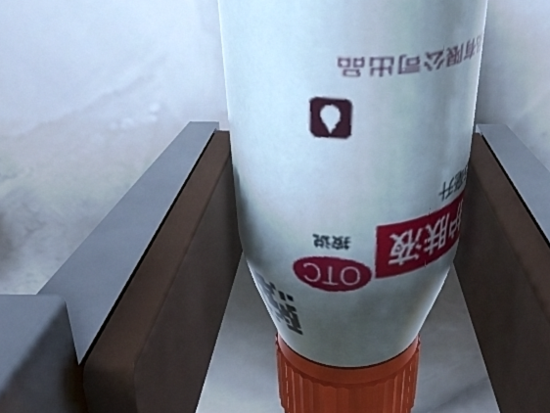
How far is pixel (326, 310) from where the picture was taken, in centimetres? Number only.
7.0
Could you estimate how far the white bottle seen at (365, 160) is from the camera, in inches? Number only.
2.4
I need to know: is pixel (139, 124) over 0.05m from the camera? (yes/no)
yes
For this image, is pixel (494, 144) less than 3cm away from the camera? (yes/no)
no
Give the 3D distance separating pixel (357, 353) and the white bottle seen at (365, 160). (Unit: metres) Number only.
0.028
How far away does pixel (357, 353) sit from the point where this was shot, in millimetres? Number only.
76
